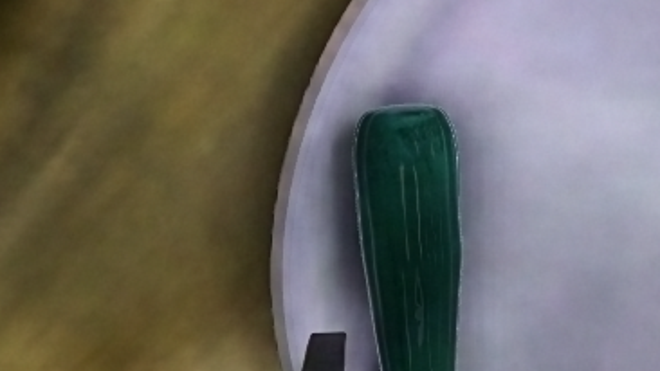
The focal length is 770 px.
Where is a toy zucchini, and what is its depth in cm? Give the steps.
Position in the image: (415, 328)
Opposite edges: (369, 307), (459, 303)
Apparent size = sqrt((459 - 369)^2 + (307 - 303)^2) = 90 px
True size ≈ 2.2 cm
Distance = focal length * true size / apparent size = 770 * 2.2 / 90 = 18.8 cm
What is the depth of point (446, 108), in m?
0.195
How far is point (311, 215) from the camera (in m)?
0.190
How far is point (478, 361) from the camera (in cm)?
21.3
